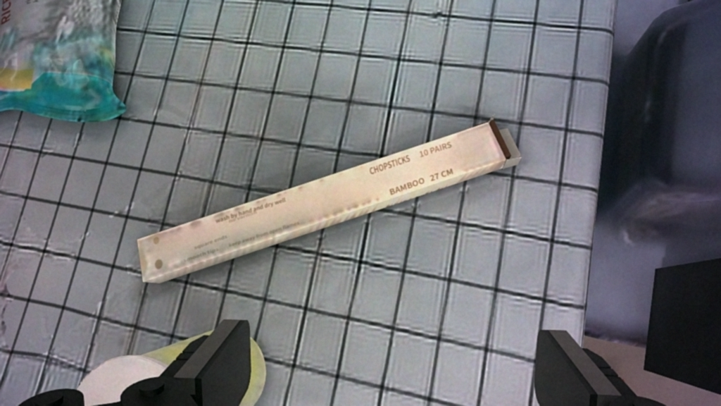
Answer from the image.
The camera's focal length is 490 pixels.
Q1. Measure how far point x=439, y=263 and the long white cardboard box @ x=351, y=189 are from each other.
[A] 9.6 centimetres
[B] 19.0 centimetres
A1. A

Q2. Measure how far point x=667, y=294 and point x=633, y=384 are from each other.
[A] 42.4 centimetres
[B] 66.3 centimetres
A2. A

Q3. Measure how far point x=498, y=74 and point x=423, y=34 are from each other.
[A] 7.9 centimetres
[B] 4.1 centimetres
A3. A

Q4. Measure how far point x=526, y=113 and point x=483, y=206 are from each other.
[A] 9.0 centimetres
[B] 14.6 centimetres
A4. A

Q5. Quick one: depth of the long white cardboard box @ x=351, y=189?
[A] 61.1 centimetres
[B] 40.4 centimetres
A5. B

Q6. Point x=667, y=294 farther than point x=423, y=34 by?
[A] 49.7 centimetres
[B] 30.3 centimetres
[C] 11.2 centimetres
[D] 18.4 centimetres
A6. D

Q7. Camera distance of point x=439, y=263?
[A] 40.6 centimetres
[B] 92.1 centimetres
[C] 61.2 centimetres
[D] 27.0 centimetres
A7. A

